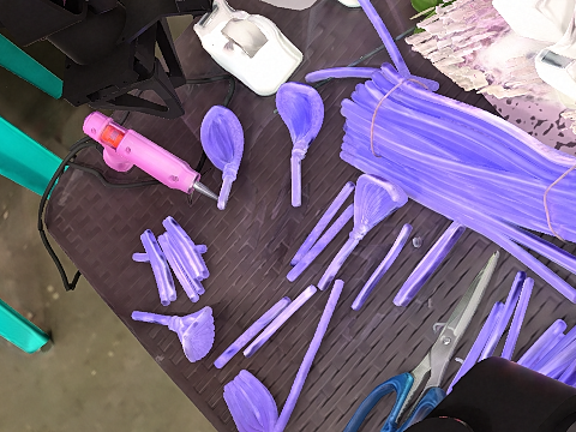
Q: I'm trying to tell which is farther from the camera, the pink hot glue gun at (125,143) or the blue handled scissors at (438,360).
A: the pink hot glue gun
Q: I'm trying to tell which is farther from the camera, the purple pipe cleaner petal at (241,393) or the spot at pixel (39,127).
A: the spot at pixel (39,127)
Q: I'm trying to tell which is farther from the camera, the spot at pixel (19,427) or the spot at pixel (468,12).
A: the spot at pixel (19,427)
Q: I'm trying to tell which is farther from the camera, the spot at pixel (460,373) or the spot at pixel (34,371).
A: the spot at pixel (34,371)
